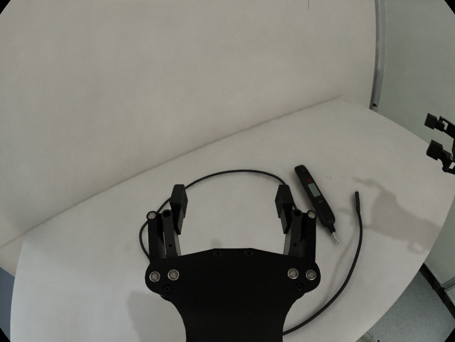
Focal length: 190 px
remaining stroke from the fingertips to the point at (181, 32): 0.309 m.
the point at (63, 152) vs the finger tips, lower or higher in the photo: Higher.
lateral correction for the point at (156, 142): Left: 0.166 m.
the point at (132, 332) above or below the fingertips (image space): Below.
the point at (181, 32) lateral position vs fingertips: Left: 0.094 m.
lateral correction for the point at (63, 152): Left.
